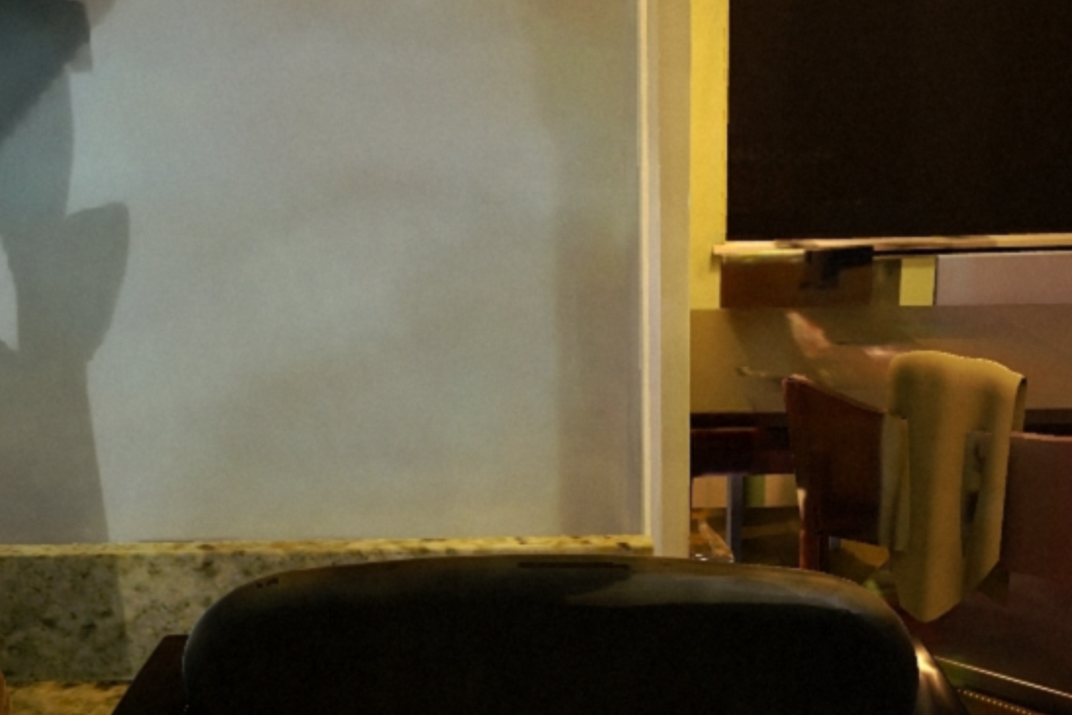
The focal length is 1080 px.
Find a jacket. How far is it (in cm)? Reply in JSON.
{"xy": [922, 379], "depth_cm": 134.7}
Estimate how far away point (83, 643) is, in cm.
76.6
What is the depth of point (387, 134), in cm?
68.8
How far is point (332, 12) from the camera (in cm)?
67.0
